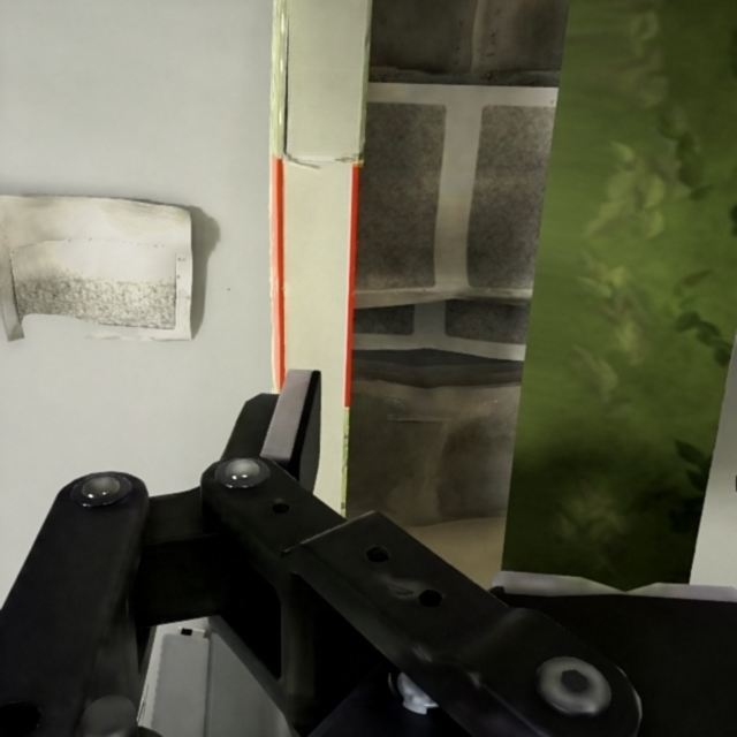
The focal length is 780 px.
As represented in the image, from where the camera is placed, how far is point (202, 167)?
1.038 ft

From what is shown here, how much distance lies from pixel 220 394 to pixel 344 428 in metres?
0.139

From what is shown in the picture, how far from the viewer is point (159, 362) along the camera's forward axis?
347 mm

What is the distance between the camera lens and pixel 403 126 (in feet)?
0.850

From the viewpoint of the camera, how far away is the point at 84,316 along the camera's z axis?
1.094 feet

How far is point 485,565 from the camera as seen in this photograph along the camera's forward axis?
31.2 cm

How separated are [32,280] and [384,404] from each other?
0.506ft

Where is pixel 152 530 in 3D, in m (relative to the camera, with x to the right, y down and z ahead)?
(-0.030, 0.022, 0.107)

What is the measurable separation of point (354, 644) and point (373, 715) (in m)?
0.022

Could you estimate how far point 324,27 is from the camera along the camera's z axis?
0.190 metres

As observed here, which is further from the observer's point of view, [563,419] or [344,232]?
[344,232]

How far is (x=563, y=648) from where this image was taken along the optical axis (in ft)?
0.241

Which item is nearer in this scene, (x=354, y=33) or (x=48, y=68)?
(x=354, y=33)

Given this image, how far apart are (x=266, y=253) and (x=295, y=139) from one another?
0.136 meters

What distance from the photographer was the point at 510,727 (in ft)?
0.222

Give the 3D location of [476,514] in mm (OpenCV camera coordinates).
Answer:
(47, 63, 340)

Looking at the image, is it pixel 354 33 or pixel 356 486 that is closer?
pixel 354 33

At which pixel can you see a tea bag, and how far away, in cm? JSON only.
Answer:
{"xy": [138, 259], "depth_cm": 32.1}
